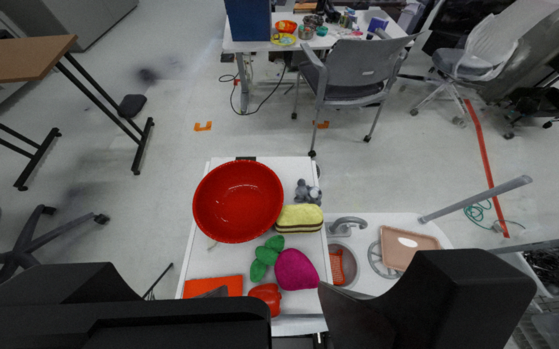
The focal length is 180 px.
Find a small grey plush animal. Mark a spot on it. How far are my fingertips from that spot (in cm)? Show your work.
Where the fingertips would meet: pixel (273, 287), depth ~ 14.0 cm
Small grey plush animal: pixel (311, 193), depth ~ 33.6 cm
Forward = object depth - fingertip depth = 33.6 - 14.0 = 19.6 cm
Right of the fingertips ~ 6.6 cm
Down from the fingertips ~ -5.3 cm
Straight-line distance = sqrt(forward**2 + right**2 + down**2) = sqrt(19.6**2 + 6.6**2 + (-5.3)**2) = 21.3 cm
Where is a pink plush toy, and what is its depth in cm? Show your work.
Position in the image: (291, 260)
Edge pixels: (256, 256), (315, 270)
Size in the image = sqrt((315 - 256)**2 + (270 - 256)**2) = 61 px
True size ~ 10.0 cm
Distance = focal length * true size / size in the image = 180 * 10.0 / 61 = 29.5 cm
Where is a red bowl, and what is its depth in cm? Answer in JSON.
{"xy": [247, 204], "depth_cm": 36.3}
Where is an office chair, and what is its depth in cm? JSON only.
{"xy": [456, 68], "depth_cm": 125.9}
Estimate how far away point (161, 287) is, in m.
0.987
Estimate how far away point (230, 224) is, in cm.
34.2
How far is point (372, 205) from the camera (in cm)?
123.3
